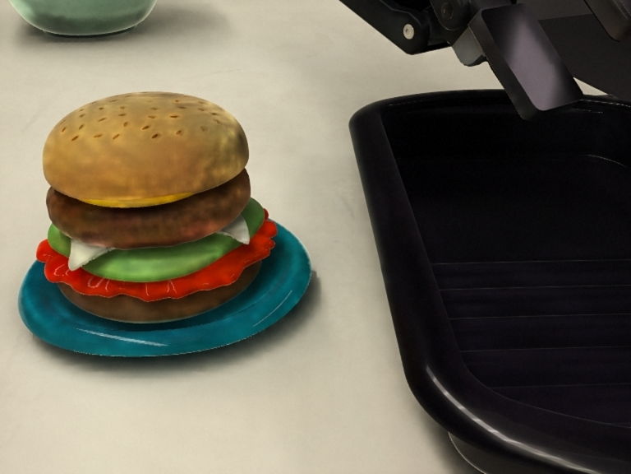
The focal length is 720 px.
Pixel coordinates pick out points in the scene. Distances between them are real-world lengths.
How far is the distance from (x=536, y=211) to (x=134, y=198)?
0.600 feet

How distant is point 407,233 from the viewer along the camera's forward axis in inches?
9.39

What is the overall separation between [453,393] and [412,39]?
0.124 m

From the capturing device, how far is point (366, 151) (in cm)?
30.0

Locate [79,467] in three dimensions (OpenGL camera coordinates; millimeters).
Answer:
(-63, -61, -193)

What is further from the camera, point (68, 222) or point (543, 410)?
point (68, 222)

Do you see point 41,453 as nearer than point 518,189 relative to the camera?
Yes

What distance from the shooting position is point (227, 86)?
468 millimetres

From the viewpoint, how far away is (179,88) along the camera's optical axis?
0.465 m

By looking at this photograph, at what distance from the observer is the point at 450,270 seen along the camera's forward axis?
0.891 feet

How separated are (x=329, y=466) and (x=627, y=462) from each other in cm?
7.5

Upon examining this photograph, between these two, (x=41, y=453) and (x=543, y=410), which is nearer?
(x=543, y=410)

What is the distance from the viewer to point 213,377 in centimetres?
22.4

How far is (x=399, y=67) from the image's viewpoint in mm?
506

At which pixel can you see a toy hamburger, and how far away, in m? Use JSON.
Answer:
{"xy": [177, 187], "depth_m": 0.212}

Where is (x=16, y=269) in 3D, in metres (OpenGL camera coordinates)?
(-0.115, -0.012, -0.277)

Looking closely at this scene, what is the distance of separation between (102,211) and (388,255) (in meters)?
0.090

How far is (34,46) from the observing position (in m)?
0.549
